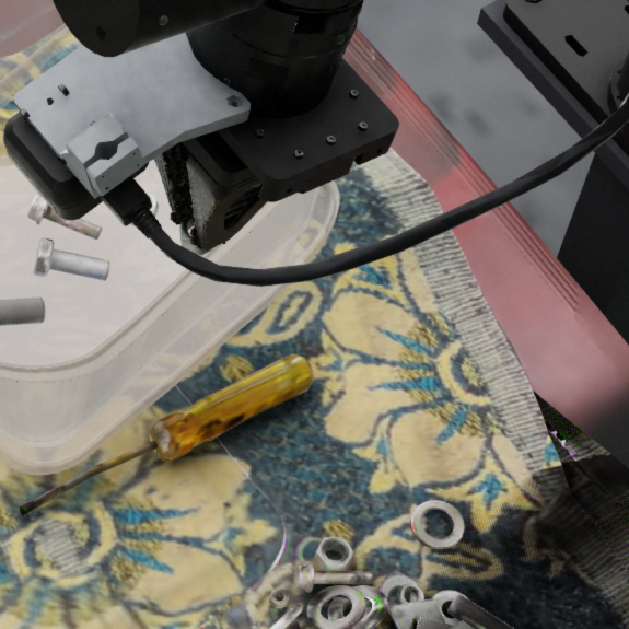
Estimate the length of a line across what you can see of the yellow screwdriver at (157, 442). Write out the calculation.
True span ≈ 14.8 cm
Opposite edges: (19, 512), (311, 367)
Span in pixels = √((311 - 19)² + (512 - 367)²) = 326 px
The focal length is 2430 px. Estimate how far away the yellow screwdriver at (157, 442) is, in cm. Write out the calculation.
Distance from the camera = focal length · true span / span in pixels = 2430 · 14.8 / 326 = 110.3 cm
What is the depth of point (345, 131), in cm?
91.0
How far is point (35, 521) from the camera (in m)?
1.054
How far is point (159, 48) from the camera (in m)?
0.897
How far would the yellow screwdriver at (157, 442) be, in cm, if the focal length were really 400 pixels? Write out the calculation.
Distance from the camera = focal length · true span / span in pixels = 400 · 14.8 / 326 = 18.2 cm
